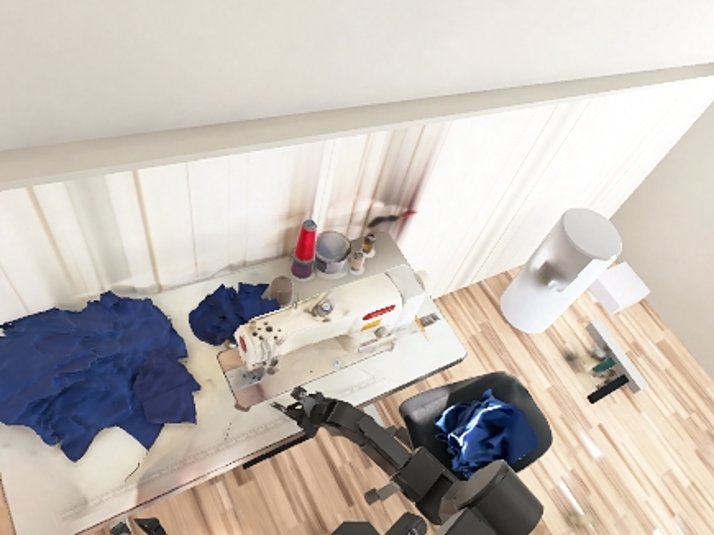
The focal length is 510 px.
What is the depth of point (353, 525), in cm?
177.0
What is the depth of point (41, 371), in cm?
118.2
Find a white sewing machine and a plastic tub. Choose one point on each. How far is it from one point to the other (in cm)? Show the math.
White sewing machine: at (288, 361), depth ≈ 145.1 cm
Plastic tub: at (335, 248), depth ≈ 160.6 cm
Difference across the image ≈ 35.6 cm
Depth difference = 160.6 - 145.1 = 15.5 cm
Straight-line distance = √(difference across the image² + depth difference²) = √(35.6² + 15.5²) = 38.8 cm
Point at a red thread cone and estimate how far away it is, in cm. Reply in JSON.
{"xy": [306, 238], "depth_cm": 147.0}
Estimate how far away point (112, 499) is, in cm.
114.8
